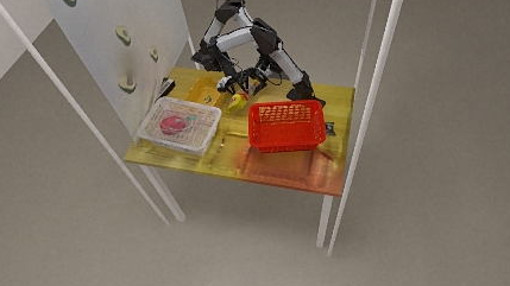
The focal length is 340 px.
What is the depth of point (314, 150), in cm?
154.9
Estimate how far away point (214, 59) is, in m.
1.521
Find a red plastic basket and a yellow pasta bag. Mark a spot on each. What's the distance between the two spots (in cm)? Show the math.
Red plastic basket: pixel (289, 139), depth ≈ 157.9 cm
Yellow pasta bag: pixel (238, 100), depth ≈ 159.6 cm
Gap across the image ≈ 30.5 cm
Depth gap = 159.6 − 157.9 = 1.7 cm
Total distance = √(gap across the image² + depth gap²) = √(30.5² + 1.7²) = 30.5 cm
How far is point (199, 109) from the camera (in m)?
1.596
